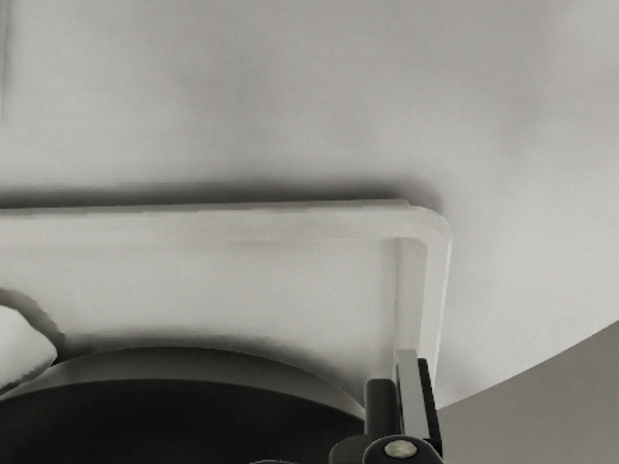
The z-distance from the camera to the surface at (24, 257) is 12.4 inches.
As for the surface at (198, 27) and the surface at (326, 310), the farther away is the surface at (326, 310).
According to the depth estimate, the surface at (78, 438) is 12.0 inches from the camera.
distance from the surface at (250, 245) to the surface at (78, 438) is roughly 3.8 inches
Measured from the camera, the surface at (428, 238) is 10.6 inches away.
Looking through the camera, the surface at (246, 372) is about 13.4 inches away.
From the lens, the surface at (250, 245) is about 12.1 inches away.
